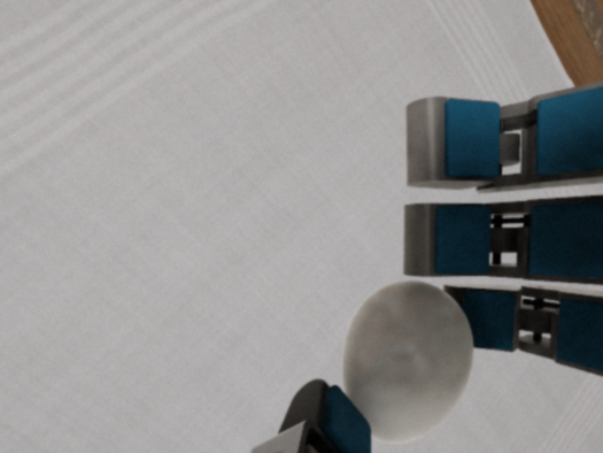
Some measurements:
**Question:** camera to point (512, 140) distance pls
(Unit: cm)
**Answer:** ~10.9 cm.

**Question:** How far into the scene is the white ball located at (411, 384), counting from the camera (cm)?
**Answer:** ~9.6 cm.

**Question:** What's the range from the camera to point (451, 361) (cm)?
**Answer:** ~9.7 cm.

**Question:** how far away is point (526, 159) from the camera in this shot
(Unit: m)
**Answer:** ~0.104 m.

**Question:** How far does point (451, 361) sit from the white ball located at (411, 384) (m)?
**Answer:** ~0.015 m.

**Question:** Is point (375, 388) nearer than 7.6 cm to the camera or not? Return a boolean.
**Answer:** False

